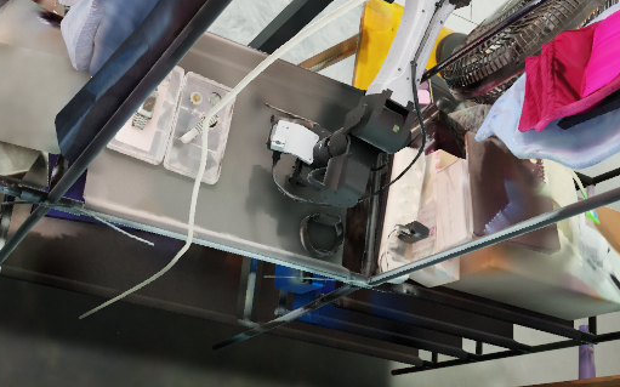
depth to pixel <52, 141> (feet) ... 3.9
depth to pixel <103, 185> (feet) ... 4.1
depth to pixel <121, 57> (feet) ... 2.9
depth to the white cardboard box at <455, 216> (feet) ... 4.6
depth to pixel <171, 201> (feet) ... 4.3
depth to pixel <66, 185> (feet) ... 3.7
